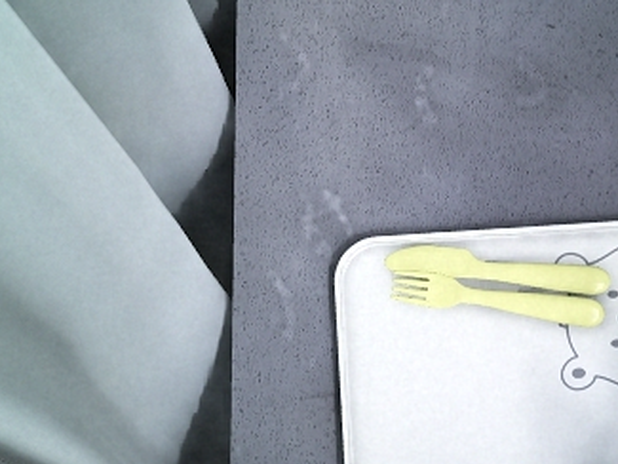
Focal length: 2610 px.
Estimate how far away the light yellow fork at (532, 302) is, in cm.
189.2
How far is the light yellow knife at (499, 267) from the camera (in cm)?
189.9
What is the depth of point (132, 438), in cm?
177.9
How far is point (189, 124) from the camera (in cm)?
185.4
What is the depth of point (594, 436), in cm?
188.3
